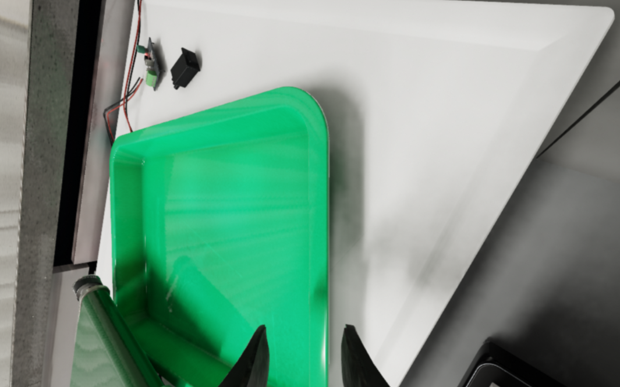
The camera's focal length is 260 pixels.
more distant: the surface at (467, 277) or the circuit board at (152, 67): The surface at (467, 277).
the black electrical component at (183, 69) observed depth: 27.1 centimeters.
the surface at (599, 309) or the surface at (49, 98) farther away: The surface at (599, 309).
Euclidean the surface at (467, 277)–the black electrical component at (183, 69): 87.1 centimeters.
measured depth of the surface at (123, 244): 33.2 centimeters.
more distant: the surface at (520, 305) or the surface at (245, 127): The surface at (520, 305).
